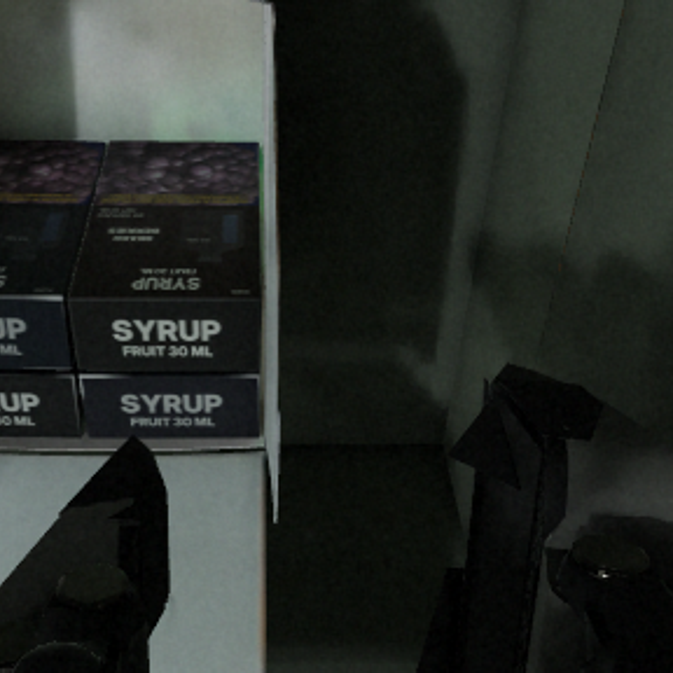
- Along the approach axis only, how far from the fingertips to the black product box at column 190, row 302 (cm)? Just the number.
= 9.3
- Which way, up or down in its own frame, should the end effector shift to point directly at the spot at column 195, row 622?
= down
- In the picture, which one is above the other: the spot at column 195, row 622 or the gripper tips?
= the gripper tips
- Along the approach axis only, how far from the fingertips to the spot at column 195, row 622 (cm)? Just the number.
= 6.4
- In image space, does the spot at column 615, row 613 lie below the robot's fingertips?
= yes
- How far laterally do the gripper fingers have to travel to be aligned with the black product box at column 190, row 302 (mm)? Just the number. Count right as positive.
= -26
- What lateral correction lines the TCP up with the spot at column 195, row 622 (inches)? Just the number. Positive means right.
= -1.0
